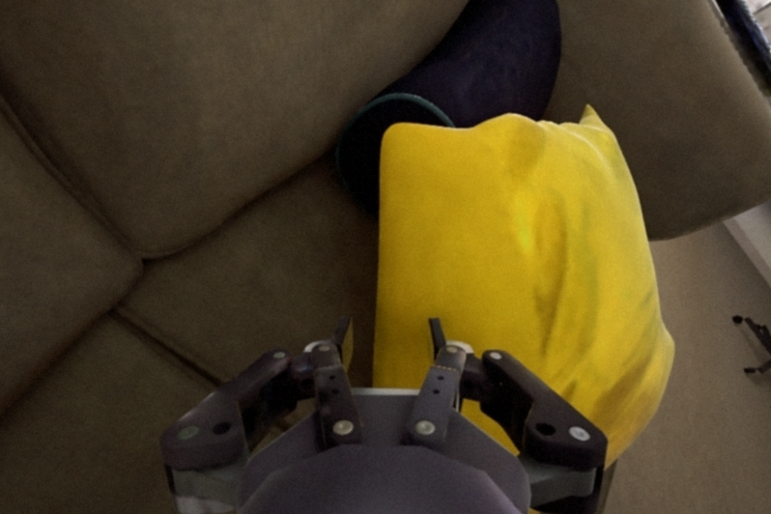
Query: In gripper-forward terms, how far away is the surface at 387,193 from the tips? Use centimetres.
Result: 2.0 cm
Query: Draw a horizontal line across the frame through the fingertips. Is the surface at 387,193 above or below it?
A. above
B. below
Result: A. above
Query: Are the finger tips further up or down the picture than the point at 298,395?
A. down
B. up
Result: B. up
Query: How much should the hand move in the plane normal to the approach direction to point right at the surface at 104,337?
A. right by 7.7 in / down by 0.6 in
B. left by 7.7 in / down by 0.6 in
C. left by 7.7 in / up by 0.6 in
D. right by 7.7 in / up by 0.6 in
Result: B. left by 7.7 in / down by 0.6 in
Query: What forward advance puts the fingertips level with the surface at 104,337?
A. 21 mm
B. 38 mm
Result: A. 21 mm
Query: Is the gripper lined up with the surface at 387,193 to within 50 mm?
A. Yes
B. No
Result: B. No
